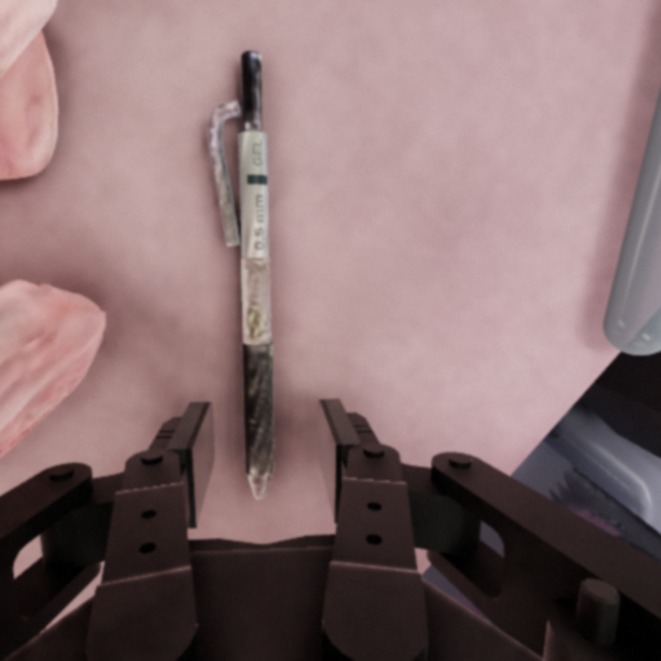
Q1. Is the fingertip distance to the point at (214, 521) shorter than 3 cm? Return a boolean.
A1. False

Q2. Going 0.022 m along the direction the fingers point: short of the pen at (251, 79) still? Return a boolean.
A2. False

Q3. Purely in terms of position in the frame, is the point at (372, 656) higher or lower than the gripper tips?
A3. Lower.

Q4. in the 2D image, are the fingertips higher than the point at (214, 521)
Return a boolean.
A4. True.

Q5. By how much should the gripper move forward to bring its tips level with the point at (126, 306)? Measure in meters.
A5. ~0.016 m.

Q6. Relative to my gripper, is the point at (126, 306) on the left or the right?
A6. Left.

